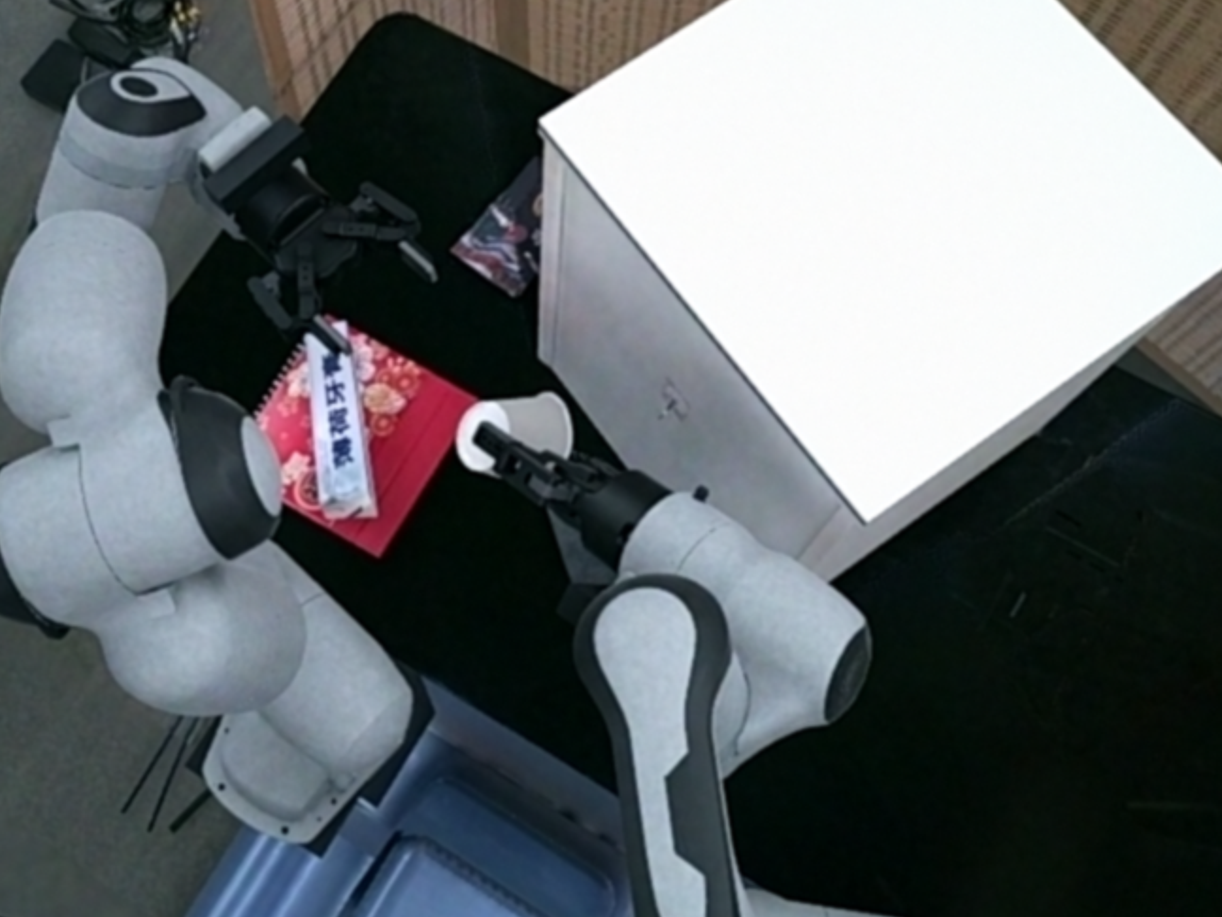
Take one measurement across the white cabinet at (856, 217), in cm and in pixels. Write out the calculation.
Real size ≈ 59.9 cm
Opposite edges: (601, 431), (1083, 28)
Size in pixels = √((1083 − 601)² + (431 − 28)²) = 628 px
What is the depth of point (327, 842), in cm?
151.2
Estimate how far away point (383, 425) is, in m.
1.679
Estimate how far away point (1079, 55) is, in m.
1.170
